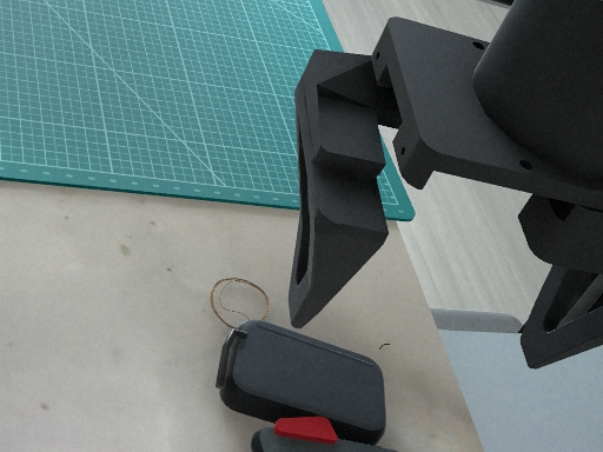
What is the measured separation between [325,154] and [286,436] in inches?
5.33

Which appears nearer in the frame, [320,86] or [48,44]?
[320,86]

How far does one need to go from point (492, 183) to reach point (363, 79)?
0.06 metres

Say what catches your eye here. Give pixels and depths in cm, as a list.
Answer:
- black rounded case (269, 365): 38.2 cm

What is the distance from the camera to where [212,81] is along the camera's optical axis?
530 millimetres

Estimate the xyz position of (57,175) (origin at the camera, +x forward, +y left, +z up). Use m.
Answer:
(0.434, 0.108, 0.022)

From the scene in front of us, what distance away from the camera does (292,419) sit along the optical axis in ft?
1.21

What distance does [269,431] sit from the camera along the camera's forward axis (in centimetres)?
36.5

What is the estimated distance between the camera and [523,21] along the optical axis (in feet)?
0.85

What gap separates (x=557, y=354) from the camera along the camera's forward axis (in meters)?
0.34

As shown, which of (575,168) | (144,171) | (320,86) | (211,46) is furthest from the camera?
(211,46)

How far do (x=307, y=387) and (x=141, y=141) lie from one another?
0.522 feet

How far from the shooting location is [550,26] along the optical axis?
0.824 feet

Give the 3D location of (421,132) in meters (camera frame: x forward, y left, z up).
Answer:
(0.254, -0.031, 0.024)

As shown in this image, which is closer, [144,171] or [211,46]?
[144,171]

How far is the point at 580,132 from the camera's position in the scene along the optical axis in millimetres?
257

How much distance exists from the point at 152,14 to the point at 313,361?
0.26m

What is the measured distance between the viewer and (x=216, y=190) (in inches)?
18.36
